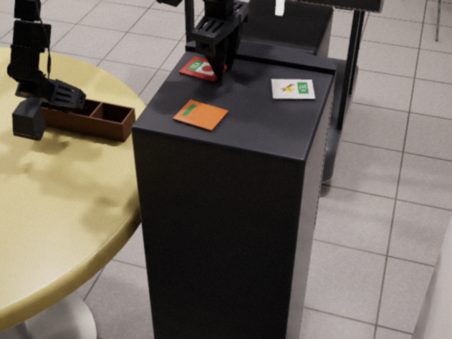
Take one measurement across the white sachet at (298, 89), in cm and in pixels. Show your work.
Actual span ≈ 7.5 cm
Opposite edges: (272, 89), (313, 89)
Span in the image = 313 - 272 = 41 px
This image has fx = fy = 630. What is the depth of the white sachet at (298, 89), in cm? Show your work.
Depth = focal length × actual span / span in the image = 630 × 7.5 / 41 = 115.2 cm
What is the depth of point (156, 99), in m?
1.125
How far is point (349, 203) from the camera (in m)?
2.370
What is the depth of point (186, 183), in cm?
110.4
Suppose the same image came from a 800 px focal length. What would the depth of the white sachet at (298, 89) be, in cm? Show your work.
Depth = focal length × actual span / span in the image = 800 × 7.5 / 41 = 146.3 cm
